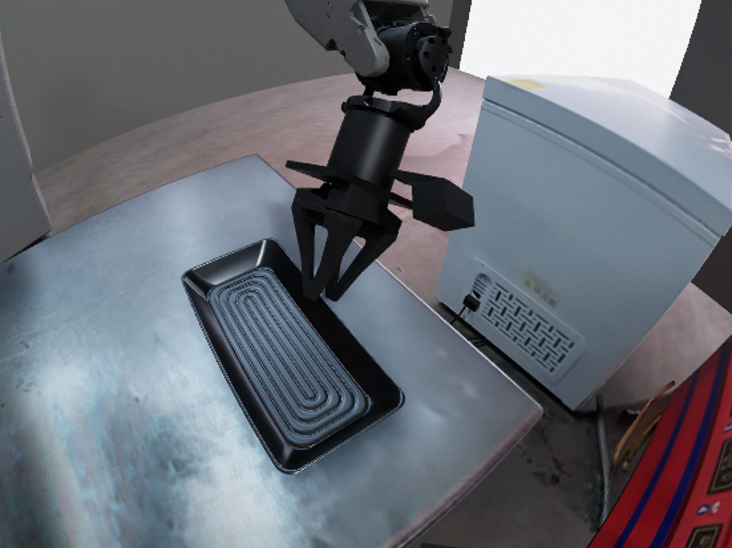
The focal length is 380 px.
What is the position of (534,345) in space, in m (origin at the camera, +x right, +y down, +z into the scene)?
(0.502, 0.214, 1.026)

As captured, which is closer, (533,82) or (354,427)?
(354,427)

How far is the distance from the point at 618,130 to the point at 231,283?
77.3cm

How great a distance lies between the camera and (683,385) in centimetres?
85.8

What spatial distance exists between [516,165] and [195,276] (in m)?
0.78

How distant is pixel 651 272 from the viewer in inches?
25.63

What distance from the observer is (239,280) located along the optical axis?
0.34 meters

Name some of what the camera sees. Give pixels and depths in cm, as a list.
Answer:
- black rectangular tray (315, 378): 27.0 cm
- light grey appliance (567, 193): 75.4 cm

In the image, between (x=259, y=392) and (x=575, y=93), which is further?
(x=575, y=93)

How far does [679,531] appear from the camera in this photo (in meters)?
0.34

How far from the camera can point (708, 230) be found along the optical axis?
0.51m

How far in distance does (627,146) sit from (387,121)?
614 mm

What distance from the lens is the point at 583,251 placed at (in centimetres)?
77.9

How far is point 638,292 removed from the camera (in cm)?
69.5

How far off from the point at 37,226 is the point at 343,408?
2.285 ft

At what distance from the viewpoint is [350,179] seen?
254 mm

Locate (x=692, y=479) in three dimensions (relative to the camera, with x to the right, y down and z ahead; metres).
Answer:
(0.609, 0.392, 0.436)

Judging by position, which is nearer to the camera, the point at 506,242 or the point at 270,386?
the point at 270,386
